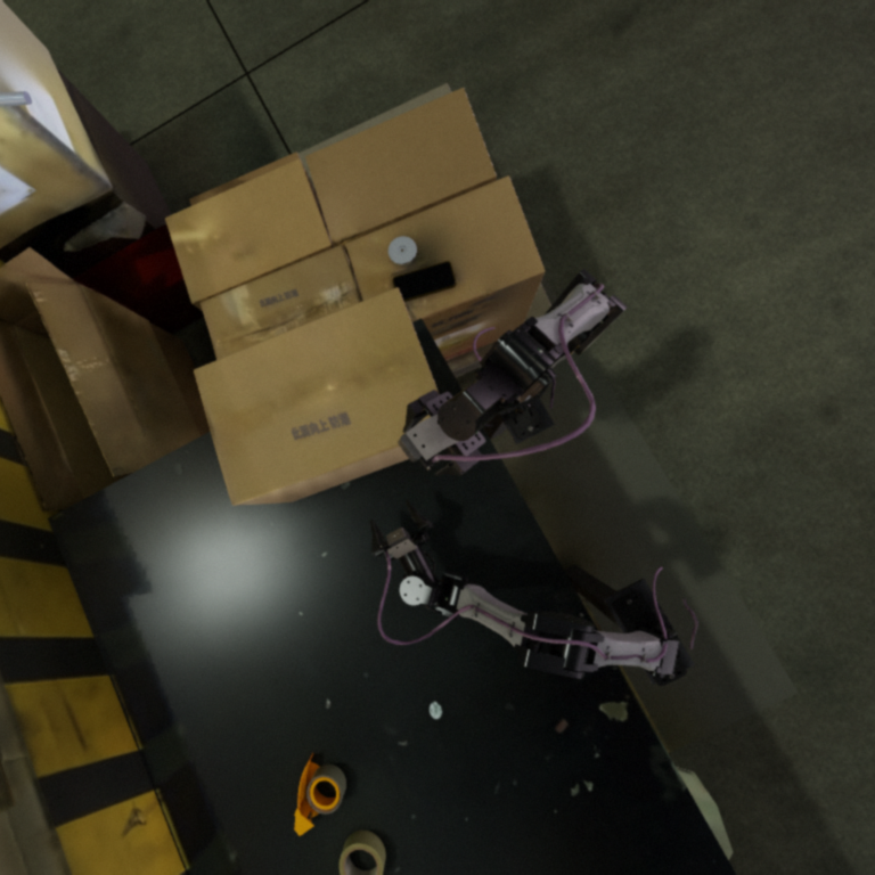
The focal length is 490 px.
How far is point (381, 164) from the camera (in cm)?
139.2
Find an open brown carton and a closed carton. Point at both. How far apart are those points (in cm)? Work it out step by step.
Open brown carton: pixel (62, 390), depth ~ 166.7 cm
Closed carton: pixel (327, 435), depth ~ 93.0 cm
Difference across the image ~ 101.1 cm
Depth difference = 166.7 - 93.0 = 73.7 cm
Total distance = sqrt(difference across the image**2 + depth difference**2) = sqrt(101.1**2 + 73.7**2) = 125.1 cm
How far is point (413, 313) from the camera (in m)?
1.344
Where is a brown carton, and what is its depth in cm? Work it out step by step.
Position in the image: (402, 186)
Edge pixels: (322, 211), (482, 141)
Span in the image = sqrt((482 - 322)**2 + (211 - 141)**2) = 175 px
Actual span ~ 48.6 cm
Distance from the camera = focal length * actual span / span in the image = 490 * 48.6 / 175 = 136.1 cm
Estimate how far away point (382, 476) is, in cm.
124.4
